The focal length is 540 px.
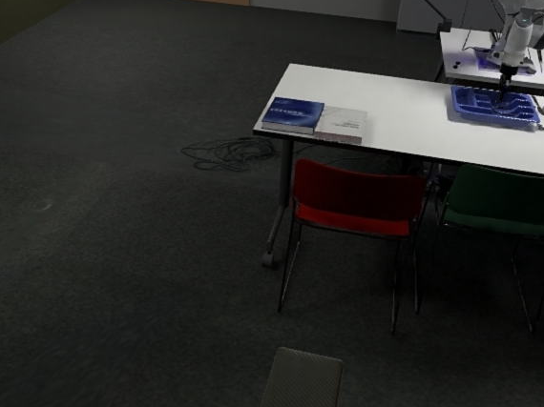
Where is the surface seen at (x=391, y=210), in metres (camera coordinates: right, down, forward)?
(0.448, 0.025, 2.019)

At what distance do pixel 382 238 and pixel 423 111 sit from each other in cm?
61.8

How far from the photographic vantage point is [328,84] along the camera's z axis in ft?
8.35

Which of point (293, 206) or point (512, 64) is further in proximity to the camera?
point (512, 64)

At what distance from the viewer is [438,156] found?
80.22 inches

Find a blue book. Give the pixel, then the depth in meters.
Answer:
(279, 109), 2.224 meters

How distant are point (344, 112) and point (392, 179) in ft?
1.54

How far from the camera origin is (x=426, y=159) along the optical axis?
204.8 centimetres

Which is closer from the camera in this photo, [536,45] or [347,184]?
[347,184]

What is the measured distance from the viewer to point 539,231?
2.17 m

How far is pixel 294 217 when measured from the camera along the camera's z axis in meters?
2.15

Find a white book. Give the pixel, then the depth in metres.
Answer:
(349, 129), 2.114 metres

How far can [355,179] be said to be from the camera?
1.91 meters

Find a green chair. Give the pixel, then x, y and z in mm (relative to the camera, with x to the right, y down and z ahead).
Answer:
(512,192), at (882, -42, 1977)

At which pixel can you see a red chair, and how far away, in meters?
(396,195), 1.952 meters

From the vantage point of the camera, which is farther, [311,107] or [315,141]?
[311,107]

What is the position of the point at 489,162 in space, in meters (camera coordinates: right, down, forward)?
(0.813, -0.154, 2.021)

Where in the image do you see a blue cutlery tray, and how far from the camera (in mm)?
(522, 105), 2397 mm

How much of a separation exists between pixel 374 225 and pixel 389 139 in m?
0.35

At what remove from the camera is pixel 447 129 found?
2.23 m

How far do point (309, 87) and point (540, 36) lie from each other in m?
1.00

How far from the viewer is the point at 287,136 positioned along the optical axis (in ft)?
6.98
